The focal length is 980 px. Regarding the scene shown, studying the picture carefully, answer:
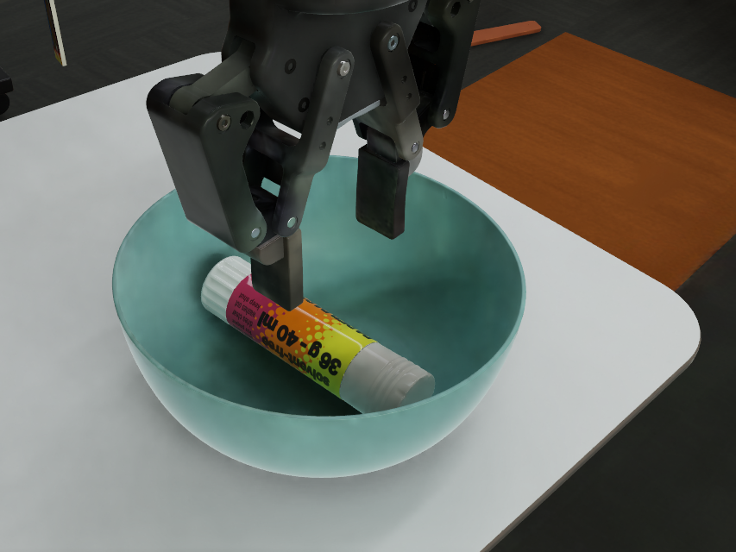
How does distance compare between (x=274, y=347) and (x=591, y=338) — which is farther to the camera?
(x=591, y=338)

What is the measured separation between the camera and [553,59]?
6.824ft

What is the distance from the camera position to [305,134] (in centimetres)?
32.5

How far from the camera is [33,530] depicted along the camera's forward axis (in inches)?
15.00

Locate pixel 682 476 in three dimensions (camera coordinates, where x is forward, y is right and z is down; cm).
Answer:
(122.8, 39.0, 24.8)

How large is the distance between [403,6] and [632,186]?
1.46 meters

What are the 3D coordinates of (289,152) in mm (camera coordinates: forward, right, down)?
(330, -26, -42)

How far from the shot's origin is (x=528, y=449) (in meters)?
0.43

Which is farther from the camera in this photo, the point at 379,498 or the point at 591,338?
the point at 591,338

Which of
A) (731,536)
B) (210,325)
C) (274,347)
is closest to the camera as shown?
(274,347)

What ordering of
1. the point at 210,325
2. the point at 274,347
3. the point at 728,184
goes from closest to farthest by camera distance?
1. the point at 274,347
2. the point at 210,325
3. the point at 728,184

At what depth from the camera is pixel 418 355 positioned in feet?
1.51

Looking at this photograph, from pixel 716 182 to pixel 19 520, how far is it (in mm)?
1575

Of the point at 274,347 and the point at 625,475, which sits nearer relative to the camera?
the point at 274,347

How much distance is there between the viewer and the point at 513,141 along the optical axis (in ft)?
5.97

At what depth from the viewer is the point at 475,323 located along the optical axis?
0.45 meters

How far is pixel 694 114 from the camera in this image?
192.8cm

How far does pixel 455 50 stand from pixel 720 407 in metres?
1.08

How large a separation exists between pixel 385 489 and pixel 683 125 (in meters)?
1.65

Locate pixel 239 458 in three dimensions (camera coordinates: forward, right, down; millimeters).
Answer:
(378, -50, 70)

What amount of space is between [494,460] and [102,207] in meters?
0.27

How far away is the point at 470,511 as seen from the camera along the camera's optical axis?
400mm

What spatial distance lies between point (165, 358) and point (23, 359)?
0.244 feet
